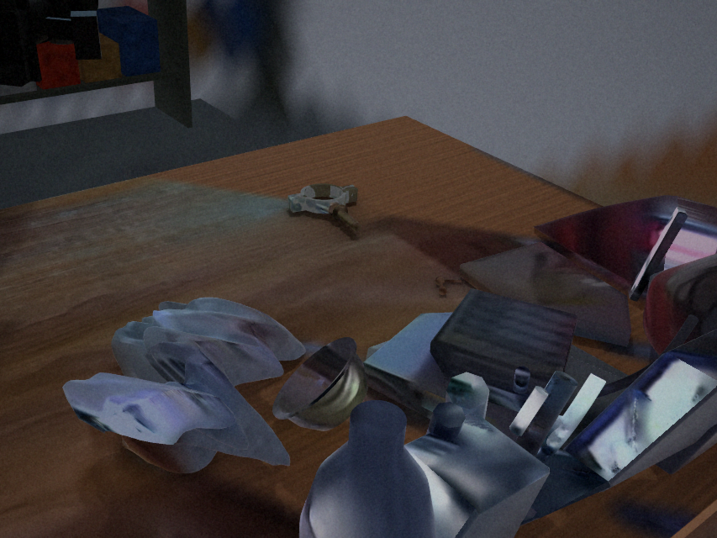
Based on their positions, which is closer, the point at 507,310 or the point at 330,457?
the point at 330,457

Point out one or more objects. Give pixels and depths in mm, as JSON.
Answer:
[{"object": "clamp", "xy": [303, 199], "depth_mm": 1027}, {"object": "metal bowl", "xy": [329, 395], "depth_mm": 631}]

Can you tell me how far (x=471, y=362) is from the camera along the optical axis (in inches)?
27.40

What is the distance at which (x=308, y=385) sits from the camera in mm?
703

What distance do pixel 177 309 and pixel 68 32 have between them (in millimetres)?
309

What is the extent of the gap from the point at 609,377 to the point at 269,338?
0.307m

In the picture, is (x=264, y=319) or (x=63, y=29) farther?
(x=63, y=29)

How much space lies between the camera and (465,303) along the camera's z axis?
31.15 inches

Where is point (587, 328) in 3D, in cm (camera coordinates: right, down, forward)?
(23.4, 6.1, 81.8)

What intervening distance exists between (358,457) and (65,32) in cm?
60.2

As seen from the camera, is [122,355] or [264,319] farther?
[264,319]

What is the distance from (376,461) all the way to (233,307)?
38.5cm

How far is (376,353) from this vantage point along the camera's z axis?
0.740 meters

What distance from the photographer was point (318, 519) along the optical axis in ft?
1.329

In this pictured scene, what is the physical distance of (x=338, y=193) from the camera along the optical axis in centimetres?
106.6

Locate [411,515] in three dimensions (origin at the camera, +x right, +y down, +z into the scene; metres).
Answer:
(0.026, 0.123, 0.398)

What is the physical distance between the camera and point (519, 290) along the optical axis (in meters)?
0.862

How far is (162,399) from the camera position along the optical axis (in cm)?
50.2
